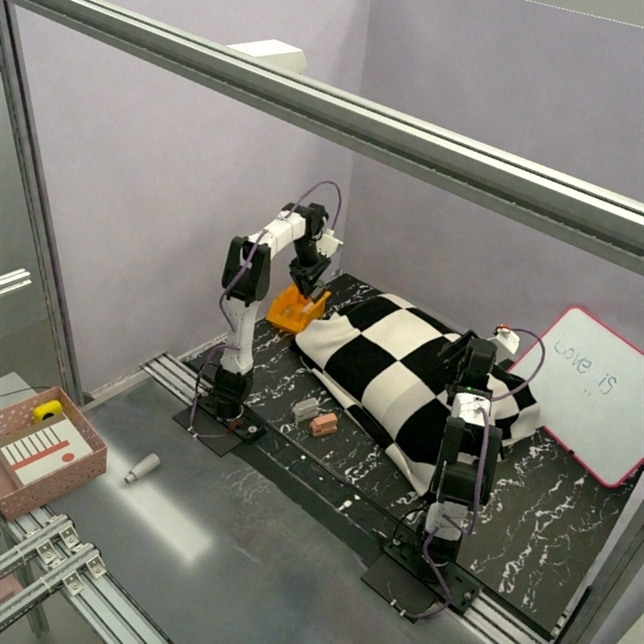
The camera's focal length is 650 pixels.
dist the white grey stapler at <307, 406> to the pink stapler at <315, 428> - 0.07 m
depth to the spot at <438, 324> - 1.75 m
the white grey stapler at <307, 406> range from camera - 1.64 m
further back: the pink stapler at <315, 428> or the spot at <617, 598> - the pink stapler at <315, 428>
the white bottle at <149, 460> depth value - 1.48 m
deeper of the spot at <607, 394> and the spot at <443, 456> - the spot at <607, 394>
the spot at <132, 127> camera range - 1.42 m
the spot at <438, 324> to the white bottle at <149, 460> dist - 0.82 m
